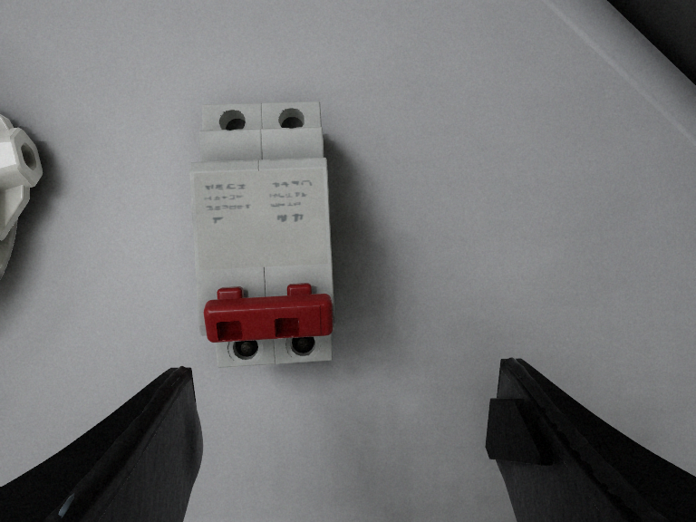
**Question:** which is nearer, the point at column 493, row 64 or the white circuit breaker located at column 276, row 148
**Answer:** Pretty sure it's the white circuit breaker located at column 276, row 148.

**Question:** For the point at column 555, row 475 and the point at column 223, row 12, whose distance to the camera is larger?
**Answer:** The point at column 223, row 12 lies farther out.

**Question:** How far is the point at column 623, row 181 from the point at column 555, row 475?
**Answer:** They're about 158 millimetres apart.

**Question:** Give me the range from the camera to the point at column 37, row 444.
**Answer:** 195 millimetres, roughly.

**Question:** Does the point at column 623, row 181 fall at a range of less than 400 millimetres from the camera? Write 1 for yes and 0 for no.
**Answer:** 1

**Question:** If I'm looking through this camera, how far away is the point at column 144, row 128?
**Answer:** That's 193 millimetres.

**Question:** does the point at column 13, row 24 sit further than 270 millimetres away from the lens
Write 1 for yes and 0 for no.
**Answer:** 0

